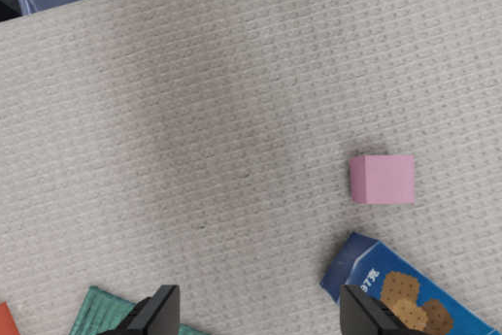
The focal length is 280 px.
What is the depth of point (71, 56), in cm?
24.0
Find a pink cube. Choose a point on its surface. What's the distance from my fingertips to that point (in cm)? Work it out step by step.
Where the fingertips would meet: at (259, 306), depth ≈ 12.5 cm
Pink cube: at (390, 171), depth ≈ 20.3 cm
Forward = object depth − fingertip depth = 20.3 − 12.5 = 7.8 cm
Right of the fingertips ≈ 9.5 cm
Down from the fingertips ≈ -5.8 cm
Straight-line distance = √(forward² + right² + down²) = √(7.8² + 9.5² + (-5.8)²) = 13.6 cm
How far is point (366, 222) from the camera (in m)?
0.24
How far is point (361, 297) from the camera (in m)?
0.11
